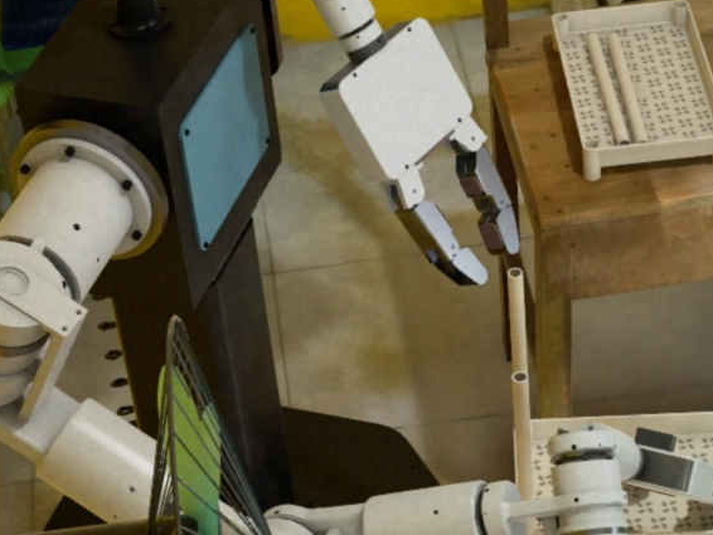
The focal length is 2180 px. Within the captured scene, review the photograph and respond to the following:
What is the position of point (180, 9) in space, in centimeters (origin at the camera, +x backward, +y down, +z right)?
(-237.3, -28.2, -19.2)

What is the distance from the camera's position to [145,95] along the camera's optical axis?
2.256 metres

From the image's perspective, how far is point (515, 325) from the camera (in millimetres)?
2467

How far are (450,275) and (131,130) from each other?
0.413m

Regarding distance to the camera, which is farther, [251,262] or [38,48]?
[38,48]

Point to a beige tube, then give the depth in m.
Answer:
[520, 324], 2.466 m

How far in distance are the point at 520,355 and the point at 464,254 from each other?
0.150 m

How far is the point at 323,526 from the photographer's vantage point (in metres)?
2.181

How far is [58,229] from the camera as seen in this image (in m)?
2.179

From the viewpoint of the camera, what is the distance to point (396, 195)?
7.847 feet

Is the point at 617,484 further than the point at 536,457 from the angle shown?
No

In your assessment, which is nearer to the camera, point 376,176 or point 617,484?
point 617,484

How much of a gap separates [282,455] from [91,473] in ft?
2.319

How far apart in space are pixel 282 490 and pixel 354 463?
0.180 m

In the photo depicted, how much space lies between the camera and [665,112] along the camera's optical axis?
9.457 ft

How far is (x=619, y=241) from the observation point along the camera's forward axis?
2.802m

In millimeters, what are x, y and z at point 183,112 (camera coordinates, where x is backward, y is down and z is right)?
(-2303, -164, -183)

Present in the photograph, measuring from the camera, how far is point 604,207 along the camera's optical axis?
2.774m
